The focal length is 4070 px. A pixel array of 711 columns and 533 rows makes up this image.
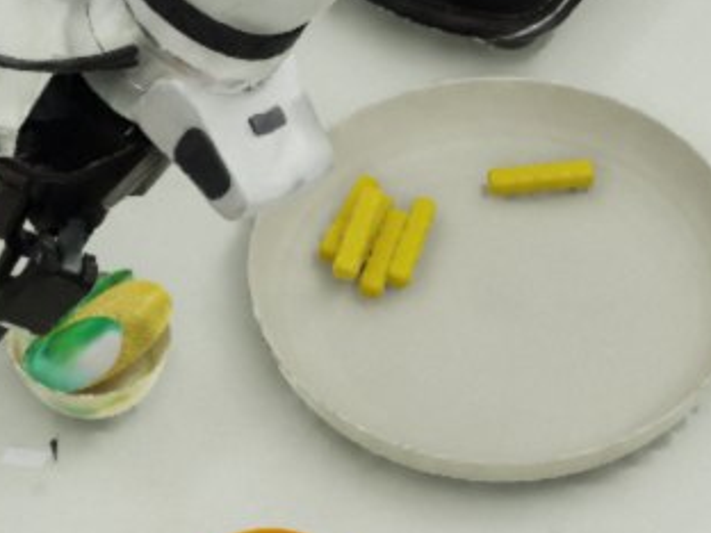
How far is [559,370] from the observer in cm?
201.1

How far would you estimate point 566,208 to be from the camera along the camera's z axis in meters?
2.08

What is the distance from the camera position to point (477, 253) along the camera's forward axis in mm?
2060

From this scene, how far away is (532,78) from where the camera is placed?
2.09 meters

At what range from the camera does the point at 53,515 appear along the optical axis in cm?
196.2

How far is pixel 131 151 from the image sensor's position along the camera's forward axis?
1.77m
